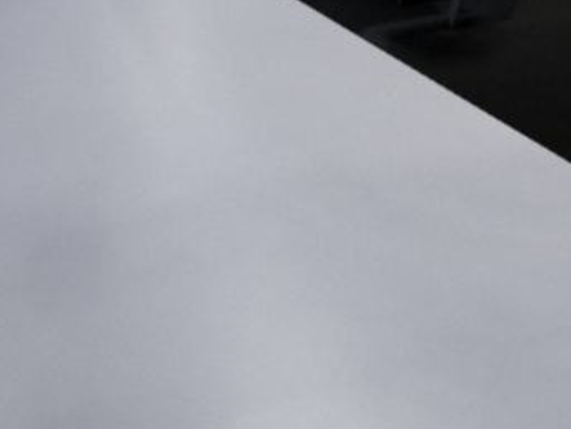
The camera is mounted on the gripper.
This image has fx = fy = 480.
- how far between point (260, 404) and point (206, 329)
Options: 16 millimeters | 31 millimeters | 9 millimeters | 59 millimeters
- 59 millimeters
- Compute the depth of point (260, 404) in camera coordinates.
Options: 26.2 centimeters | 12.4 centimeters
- 26.2 centimeters
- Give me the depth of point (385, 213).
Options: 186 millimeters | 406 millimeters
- 406 millimeters
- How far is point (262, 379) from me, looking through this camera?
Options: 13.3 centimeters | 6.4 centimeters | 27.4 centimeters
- 27.4 centimeters
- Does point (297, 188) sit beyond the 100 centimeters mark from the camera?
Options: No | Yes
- No
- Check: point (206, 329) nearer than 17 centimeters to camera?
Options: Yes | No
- No
